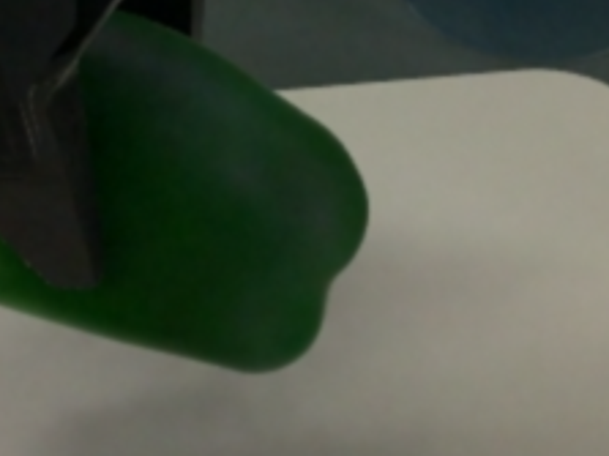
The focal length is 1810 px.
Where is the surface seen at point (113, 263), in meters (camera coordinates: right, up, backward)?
(-0.038, -0.007, -0.359)

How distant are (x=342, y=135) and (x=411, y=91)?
0.117ft

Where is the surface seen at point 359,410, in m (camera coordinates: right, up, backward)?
(0.014, -0.047, -0.468)

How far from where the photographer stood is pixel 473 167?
55.8 centimetres

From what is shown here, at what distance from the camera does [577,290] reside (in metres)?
0.52

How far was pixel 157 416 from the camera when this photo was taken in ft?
1.50

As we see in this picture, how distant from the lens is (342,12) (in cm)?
207.0

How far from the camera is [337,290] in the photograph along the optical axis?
505 mm

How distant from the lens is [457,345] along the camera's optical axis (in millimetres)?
492

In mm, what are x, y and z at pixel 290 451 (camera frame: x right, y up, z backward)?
(-3, -56, -453)

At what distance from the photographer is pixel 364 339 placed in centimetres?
49.0

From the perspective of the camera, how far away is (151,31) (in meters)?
0.36

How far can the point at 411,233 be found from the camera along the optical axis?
0.53 meters
